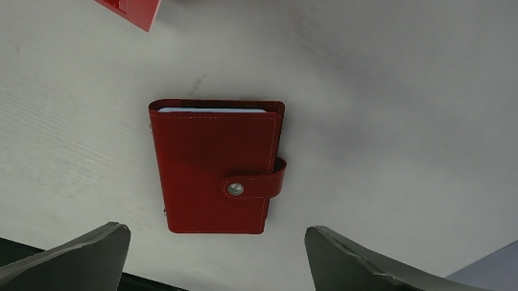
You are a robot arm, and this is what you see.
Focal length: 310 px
**gripper aperture needed for the card holder?
A: 6.7 inches
B: 3.4 inches**
B

**What's the depth to the card holder?
A: 8.1 inches
B: 15.6 inches
C: 30.0 inches**
A

